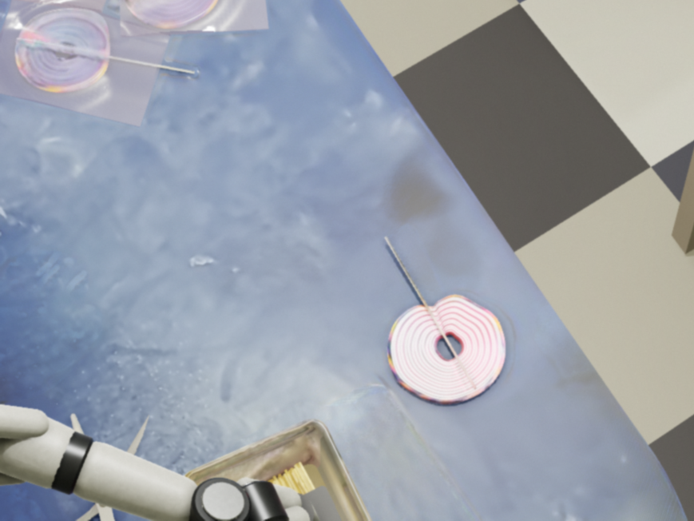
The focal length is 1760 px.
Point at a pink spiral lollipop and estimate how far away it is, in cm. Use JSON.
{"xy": [481, 365], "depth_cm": 223.8}
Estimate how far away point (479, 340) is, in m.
2.25
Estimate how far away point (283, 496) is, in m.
1.95
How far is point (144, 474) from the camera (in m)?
1.85
